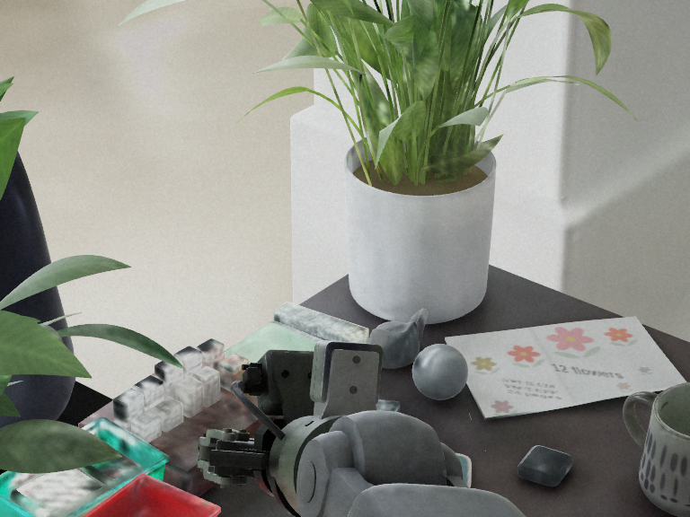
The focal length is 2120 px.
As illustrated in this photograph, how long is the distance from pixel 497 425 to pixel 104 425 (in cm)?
38.4

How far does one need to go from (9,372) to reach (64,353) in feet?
0.133

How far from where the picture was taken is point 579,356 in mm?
2167

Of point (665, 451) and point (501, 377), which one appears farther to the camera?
point (501, 377)

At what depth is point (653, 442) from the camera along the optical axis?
1.932 metres

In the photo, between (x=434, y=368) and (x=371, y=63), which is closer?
(x=434, y=368)

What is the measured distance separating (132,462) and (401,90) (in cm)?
49.8

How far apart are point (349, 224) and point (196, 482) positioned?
1.273 ft

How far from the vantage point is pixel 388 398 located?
6.920 feet

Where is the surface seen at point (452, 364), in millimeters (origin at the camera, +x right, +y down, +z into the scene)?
(105, 104, 2076)

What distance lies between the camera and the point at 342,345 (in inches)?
55.11

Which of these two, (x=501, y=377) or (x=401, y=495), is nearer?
(x=401, y=495)

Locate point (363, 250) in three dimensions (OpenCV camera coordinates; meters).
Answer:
(0.019, -0.008, 2.208)

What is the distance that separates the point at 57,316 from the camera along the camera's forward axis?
2.413m

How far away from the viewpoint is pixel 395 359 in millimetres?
2149

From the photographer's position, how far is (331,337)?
7.140ft

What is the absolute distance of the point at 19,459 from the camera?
1678 mm
